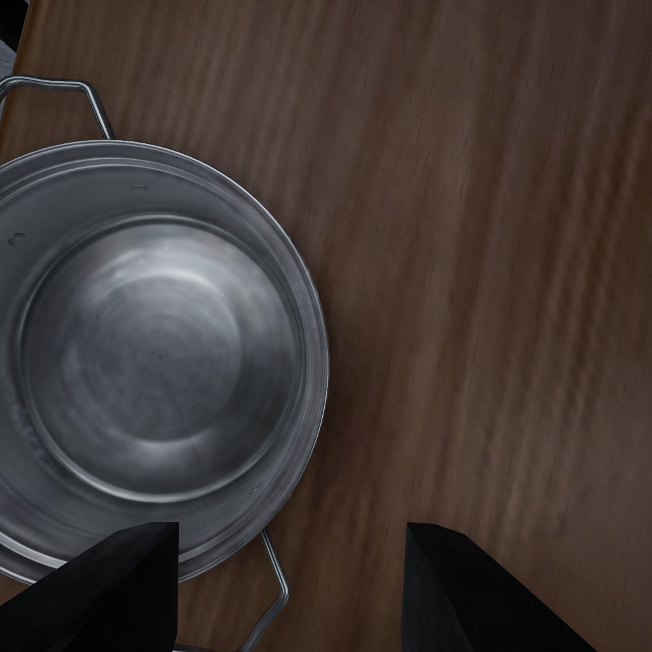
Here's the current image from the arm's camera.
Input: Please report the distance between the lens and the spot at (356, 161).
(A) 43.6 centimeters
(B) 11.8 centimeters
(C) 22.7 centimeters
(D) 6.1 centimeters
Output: (B)
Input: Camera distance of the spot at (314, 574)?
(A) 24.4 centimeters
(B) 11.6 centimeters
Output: (B)
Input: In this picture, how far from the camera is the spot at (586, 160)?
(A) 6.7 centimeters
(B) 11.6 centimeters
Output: (B)
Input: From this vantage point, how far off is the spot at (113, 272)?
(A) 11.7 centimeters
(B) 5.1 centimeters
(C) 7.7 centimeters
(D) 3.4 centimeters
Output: (A)
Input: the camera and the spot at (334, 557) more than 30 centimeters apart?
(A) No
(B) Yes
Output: (A)
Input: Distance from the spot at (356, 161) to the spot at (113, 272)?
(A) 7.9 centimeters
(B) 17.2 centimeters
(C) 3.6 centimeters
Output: (A)
